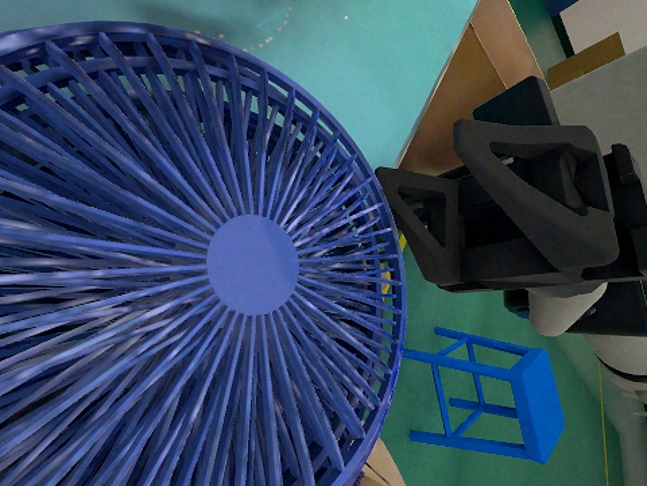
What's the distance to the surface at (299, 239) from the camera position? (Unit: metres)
0.098 m
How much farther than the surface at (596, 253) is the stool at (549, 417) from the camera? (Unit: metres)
0.870 m
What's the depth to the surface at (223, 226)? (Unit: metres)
0.078 m
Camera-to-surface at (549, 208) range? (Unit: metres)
0.117 m
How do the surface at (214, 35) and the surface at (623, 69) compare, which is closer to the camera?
The surface at (214, 35)
